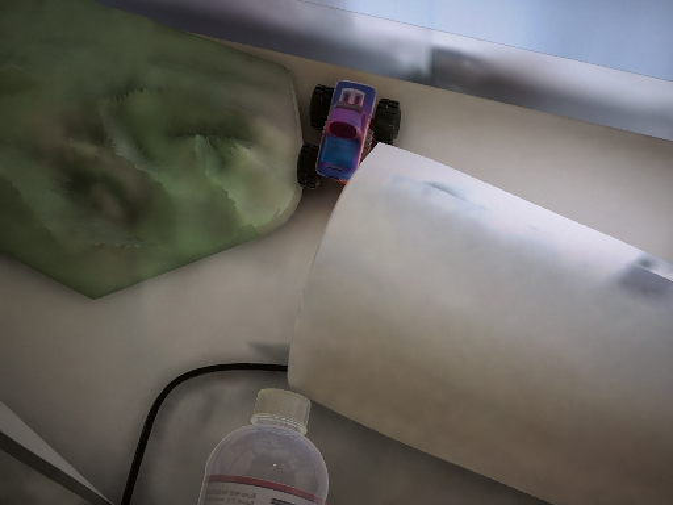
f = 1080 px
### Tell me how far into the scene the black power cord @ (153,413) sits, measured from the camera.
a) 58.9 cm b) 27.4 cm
a

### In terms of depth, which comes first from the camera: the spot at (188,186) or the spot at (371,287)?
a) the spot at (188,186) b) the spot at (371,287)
b

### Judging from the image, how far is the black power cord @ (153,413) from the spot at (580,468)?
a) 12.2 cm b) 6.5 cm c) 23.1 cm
c

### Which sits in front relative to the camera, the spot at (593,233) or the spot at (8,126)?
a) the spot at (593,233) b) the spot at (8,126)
a

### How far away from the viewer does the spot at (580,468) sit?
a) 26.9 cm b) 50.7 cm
b

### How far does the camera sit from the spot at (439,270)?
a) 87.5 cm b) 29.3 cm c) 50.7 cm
c

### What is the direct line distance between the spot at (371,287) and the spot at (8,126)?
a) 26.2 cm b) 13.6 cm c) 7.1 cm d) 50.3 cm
a

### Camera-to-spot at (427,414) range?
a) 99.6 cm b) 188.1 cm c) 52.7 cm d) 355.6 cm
c

